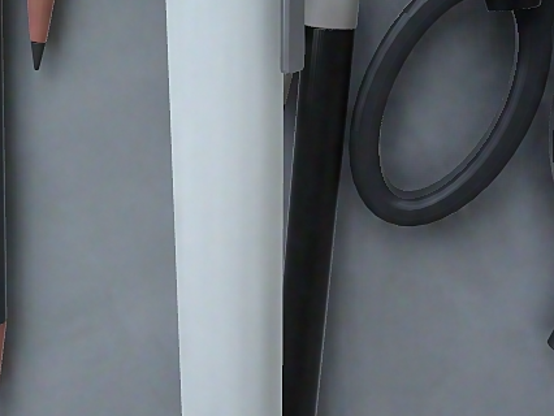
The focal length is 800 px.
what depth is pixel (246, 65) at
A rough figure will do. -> Depth: 7 cm.
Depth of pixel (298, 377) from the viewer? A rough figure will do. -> Pixel (298, 377) sits about 16 cm away.
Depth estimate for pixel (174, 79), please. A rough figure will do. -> 7 cm or so.
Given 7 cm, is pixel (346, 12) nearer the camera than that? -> nope
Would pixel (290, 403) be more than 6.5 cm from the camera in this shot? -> yep
